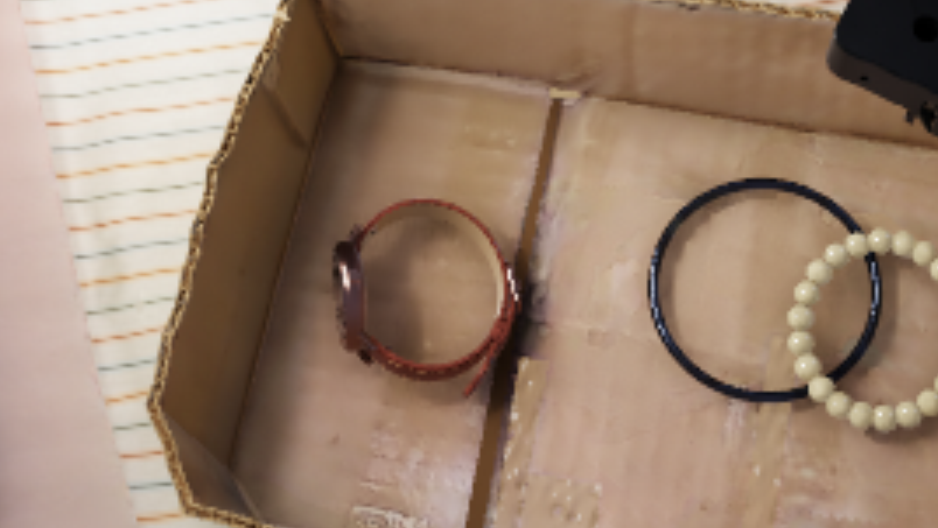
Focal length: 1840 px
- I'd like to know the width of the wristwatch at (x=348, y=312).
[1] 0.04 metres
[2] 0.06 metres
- [2] 0.06 metres
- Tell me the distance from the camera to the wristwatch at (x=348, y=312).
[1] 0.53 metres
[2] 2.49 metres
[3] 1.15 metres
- [1] 0.53 metres
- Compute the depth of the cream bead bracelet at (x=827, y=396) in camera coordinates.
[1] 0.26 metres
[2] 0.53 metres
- [2] 0.53 metres
